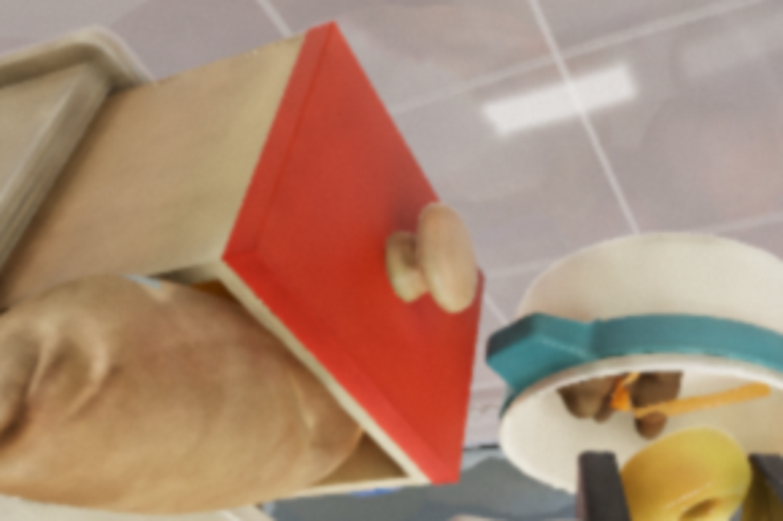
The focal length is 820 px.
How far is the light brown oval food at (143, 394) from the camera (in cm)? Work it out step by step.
Actual size ≈ 5.4 cm
Endpoints: (129, 512), (158, 278)
Size in the image = √((158 - 129)² + (512 - 278)²) = 236 px
Distance from the camera = focal length · actual size / size in the image = 820 · 5.4 / 236 = 18.8 cm
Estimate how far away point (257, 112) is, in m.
0.219
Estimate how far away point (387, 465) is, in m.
0.275
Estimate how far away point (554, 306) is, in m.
0.291
